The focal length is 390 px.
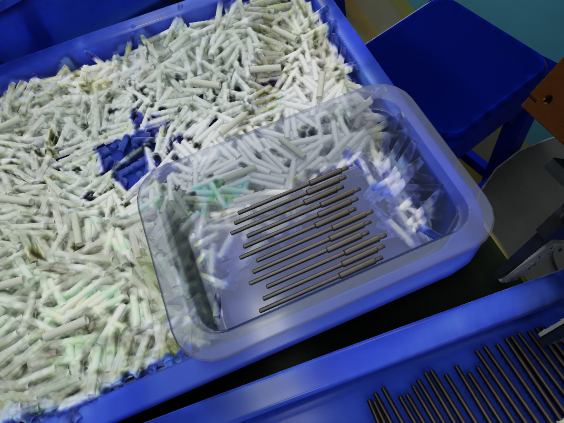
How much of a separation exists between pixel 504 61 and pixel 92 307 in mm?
757

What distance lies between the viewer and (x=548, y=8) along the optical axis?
4.637ft

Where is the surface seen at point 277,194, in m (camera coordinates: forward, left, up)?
(0.294, 0.003, 0.013)

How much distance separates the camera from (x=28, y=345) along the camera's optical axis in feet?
0.771

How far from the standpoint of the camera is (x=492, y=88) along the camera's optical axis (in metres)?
0.676

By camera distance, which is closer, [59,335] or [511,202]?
[59,335]

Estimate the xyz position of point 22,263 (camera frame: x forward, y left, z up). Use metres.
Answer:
(0.267, 0.175, -0.035)

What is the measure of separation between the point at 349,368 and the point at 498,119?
2.114 ft

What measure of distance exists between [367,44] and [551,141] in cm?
42.9

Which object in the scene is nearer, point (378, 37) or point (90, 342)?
point (90, 342)

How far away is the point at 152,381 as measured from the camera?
0.723 feet

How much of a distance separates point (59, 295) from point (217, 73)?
213 mm

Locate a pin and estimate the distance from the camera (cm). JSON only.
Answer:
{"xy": [431, 402], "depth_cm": 22.9}

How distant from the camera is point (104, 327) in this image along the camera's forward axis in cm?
24.2

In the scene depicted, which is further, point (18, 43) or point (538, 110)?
point (18, 43)

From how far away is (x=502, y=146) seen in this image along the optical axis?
897 mm

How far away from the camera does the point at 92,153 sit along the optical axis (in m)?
0.334

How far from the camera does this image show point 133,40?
351 mm
